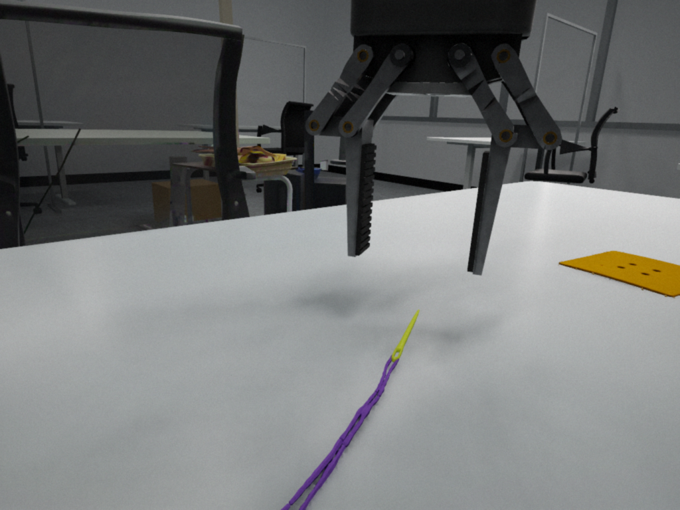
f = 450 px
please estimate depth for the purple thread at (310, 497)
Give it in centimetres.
14.7 cm
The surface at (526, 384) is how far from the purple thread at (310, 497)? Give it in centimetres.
12.5 cm
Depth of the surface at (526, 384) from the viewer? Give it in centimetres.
21.9 cm
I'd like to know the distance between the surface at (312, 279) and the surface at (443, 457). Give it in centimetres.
20.0 cm
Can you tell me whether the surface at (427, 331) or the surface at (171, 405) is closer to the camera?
The surface at (171, 405)
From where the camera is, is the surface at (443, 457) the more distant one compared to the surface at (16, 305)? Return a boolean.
False
